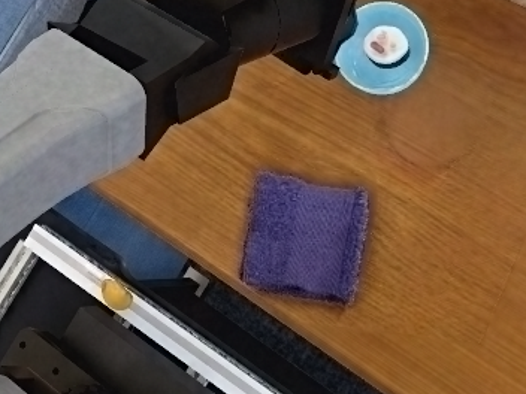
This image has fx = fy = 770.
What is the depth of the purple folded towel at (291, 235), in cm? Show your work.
Actual size ≈ 10.6 cm
Edge pixels: (248, 228), (364, 249)
Size in pixels = √((364 − 248)² + (249 − 228)²) = 118 px
Distance = focal length × actual size ÷ size in pixels = 770 × 10.6 ÷ 118 = 69.2 cm
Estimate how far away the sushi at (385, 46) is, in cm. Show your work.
Actual size ≈ 3.6 cm
Edge pixels: (374, 28), (398, 65)
Size in pixels = √((398 − 374)² + (65 − 28)²) = 44 px
Distance = focal length × actual size ÷ size in pixels = 770 × 3.6 ÷ 44 = 63.0 cm
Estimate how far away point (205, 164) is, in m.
0.72
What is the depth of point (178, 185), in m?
0.72
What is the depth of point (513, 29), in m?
0.68
